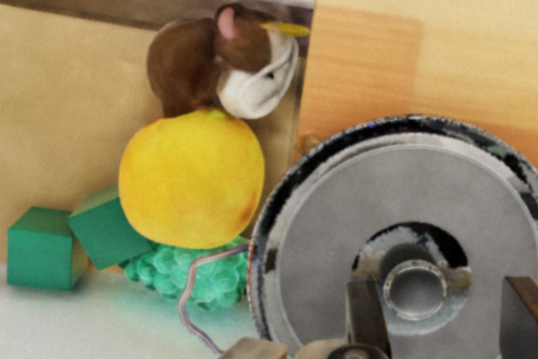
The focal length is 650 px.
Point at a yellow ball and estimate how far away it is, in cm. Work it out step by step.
Pixel: (209, 178)
Edge pixels: (119, 177), (264, 177)
Span in the image = 264 - 119 = 145 px
Real span ≈ 5.9 cm
Distance = focal length × real span / span in the image = 650 × 5.9 / 145 = 26.4 cm
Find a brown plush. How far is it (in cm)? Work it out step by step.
Pixel: (218, 66)
Edge pixels: (145, 60), (296, 60)
Span in the image = 296 - 145 = 151 px
Real span ≈ 6.1 cm
Distance = focal length × real span / span in the image = 650 × 6.1 / 151 = 26.3 cm
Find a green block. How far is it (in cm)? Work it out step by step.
Pixel: (59, 263)
Edge pixels: (42, 288), (52, 208)
Span in the image = √((52 - 42)² + (288 - 208)²) = 81 px
Real span ≈ 4.0 cm
Distance = focal length × real span / span in the image = 650 × 4.0 / 81 = 32.1 cm
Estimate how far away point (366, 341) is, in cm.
13.0
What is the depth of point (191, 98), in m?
0.263
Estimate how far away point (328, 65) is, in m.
0.214
